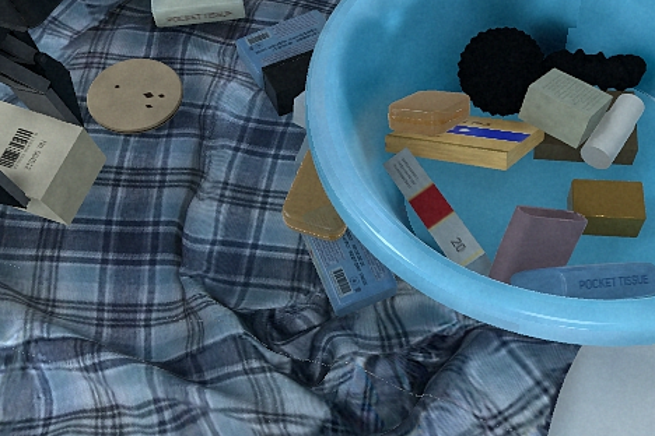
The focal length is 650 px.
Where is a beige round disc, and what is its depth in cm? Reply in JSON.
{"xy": [133, 105], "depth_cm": 49.1}
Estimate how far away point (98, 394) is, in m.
0.381
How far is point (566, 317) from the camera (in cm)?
29.1
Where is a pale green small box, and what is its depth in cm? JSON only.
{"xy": [554, 99], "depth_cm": 43.1}
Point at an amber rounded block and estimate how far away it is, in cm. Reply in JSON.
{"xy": [452, 112], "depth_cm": 43.9}
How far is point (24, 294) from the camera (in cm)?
41.9
